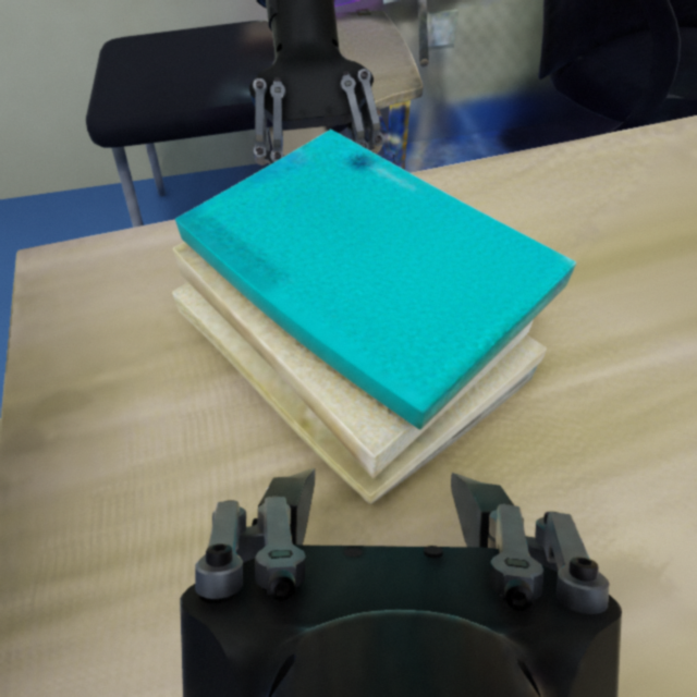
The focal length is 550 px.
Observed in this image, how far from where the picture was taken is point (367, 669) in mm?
77

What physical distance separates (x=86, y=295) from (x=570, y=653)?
0.402 m

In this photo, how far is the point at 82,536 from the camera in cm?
30.1

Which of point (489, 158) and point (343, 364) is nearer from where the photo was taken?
point (343, 364)

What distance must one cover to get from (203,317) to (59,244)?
189 millimetres

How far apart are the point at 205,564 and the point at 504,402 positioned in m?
0.269

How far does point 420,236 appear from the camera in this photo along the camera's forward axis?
1.026 feet

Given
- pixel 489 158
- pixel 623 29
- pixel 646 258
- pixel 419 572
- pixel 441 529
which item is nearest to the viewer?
pixel 419 572

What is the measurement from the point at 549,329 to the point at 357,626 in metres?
0.336

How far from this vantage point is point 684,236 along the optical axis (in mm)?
444

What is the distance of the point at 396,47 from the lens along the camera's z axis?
1264mm

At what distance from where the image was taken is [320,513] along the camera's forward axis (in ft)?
1.008

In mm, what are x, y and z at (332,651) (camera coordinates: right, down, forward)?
(-2, 46, 84)

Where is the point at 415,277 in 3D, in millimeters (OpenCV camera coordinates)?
(36, -38, 294)

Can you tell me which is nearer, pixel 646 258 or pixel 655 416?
pixel 655 416

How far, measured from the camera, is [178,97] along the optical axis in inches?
41.70

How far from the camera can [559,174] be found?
0.496m
